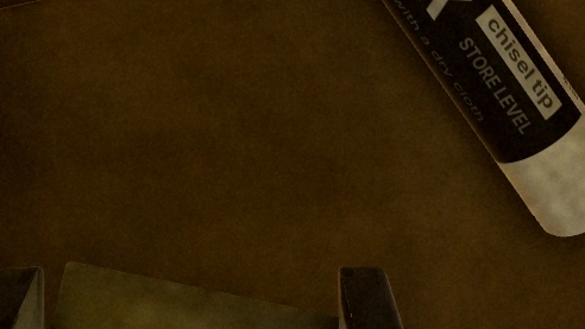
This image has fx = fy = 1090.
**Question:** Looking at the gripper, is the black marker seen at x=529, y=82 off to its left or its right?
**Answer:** Right

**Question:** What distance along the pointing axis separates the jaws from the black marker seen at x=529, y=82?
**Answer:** 27 mm

